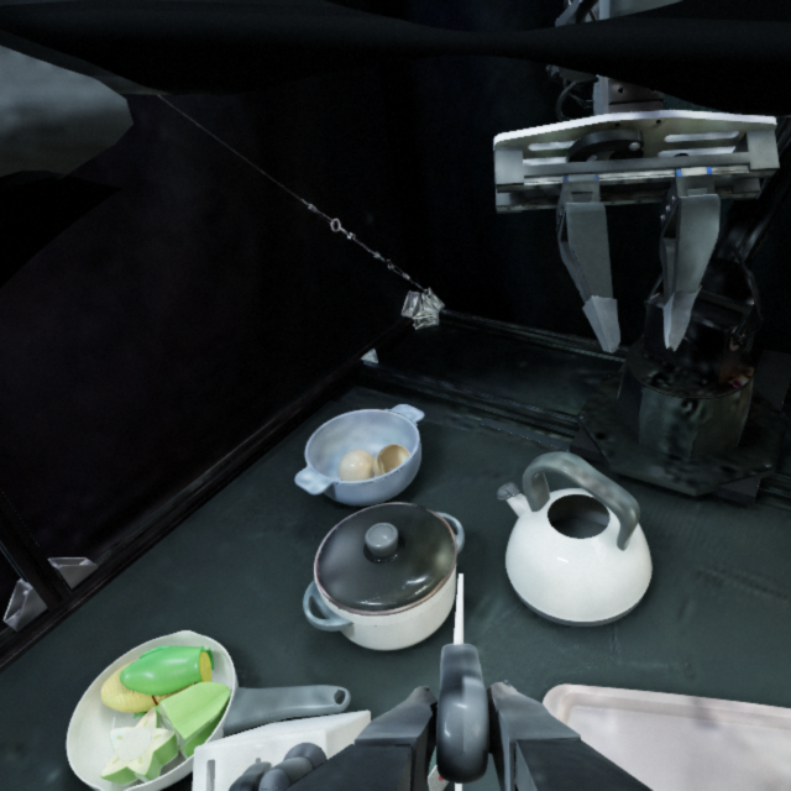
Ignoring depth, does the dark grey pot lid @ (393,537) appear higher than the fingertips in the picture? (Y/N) Y.
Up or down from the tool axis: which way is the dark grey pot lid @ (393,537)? down
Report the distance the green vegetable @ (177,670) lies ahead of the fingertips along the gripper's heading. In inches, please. 11.4
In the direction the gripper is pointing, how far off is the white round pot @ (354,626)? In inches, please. 12.4
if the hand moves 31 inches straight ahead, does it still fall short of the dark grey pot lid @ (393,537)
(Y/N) N.
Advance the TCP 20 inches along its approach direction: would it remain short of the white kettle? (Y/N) N.
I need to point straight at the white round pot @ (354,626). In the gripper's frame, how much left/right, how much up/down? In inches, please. left by 3.3; down by 7.3
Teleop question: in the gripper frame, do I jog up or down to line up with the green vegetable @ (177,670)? down
